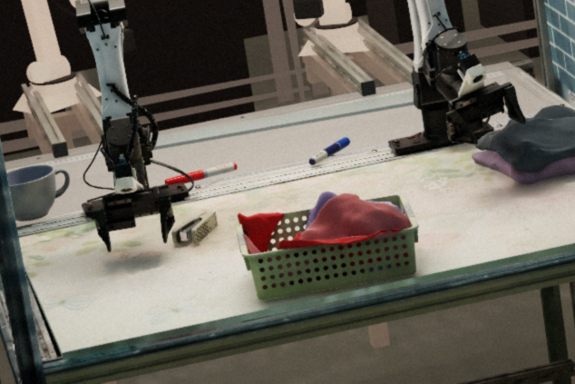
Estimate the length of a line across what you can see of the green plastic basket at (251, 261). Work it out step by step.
True span ≈ 28.9 cm
Edge pixels: (245, 261), (418, 232)
Apparent span = sqrt((418 - 245)^2 + (261 - 232)^2) = 175 px
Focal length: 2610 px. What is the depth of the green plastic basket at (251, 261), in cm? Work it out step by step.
Distance from the camera = focal length * true span / apparent span = 2610 * 28.9 / 175 = 431.0 cm
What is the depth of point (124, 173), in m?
4.578
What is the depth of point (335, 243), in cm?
426.7
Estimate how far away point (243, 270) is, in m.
4.489
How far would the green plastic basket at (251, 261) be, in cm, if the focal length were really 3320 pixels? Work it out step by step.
Distance from the camera = focal length * true span / apparent span = 3320 * 28.9 / 175 = 548.3 cm
